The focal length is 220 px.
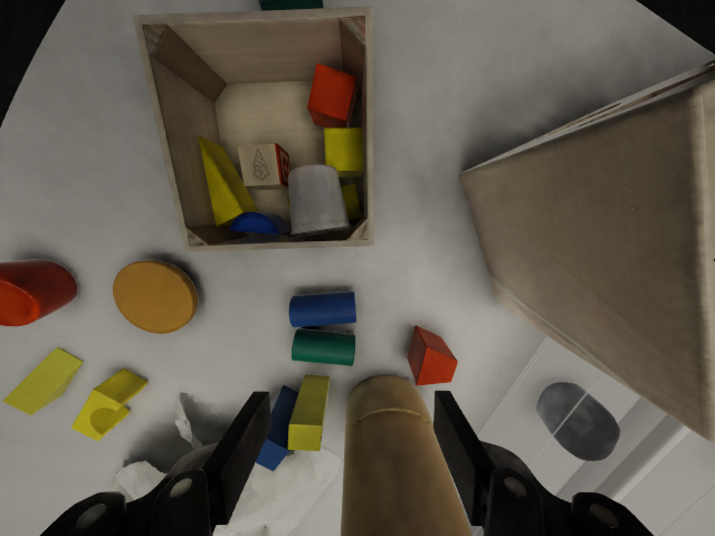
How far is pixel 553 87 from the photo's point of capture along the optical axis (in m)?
0.183

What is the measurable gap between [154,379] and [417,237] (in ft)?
1.081

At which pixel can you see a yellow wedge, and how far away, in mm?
[221,192], 169 mm

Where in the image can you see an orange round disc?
[145, 298]

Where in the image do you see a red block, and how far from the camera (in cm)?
[325,101], 15.6 cm

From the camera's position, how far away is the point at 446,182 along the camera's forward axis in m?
0.200

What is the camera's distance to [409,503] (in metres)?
0.137

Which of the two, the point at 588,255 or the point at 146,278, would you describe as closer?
the point at 588,255

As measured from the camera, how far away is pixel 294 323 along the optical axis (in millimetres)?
200

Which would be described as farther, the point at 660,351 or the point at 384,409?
the point at 384,409

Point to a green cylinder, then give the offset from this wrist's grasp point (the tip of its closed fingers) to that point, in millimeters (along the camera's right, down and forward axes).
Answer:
(344,350), offset (-10, 11, 92)

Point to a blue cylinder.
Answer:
(299, 309)

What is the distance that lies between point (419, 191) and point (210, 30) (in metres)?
0.173

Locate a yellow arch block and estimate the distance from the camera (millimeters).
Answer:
(105, 414), 237 millimeters

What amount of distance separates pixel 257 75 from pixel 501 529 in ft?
0.866

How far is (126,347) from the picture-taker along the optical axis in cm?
23.9

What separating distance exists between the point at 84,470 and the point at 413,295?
1.551 feet

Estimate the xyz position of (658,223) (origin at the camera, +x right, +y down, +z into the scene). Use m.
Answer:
(0.108, -0.016, 0.079)

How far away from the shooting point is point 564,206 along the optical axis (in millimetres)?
111

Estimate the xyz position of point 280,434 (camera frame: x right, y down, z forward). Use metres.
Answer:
(-0.071, 0.154, 0.202)

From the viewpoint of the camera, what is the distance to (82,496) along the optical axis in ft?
0.957

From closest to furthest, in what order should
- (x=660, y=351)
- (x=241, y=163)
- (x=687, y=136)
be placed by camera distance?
1. (x=687, y=136)
2. (x=660, y=351)
3. (x=241, y=163)

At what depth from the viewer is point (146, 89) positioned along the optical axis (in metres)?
0.182
